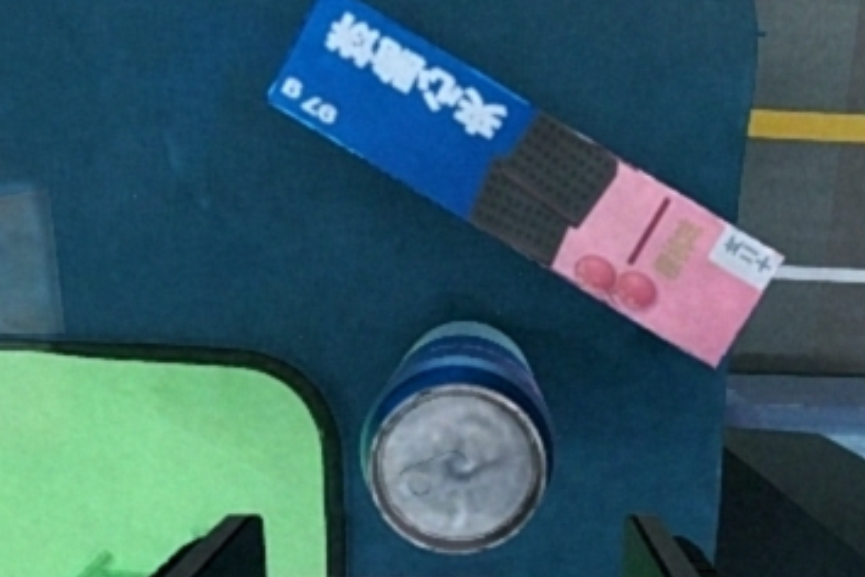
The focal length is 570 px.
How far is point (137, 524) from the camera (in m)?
0.289
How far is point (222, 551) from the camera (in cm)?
11.5
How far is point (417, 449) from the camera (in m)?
0.173
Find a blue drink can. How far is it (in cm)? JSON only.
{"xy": [456, 475], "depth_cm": 17.4}
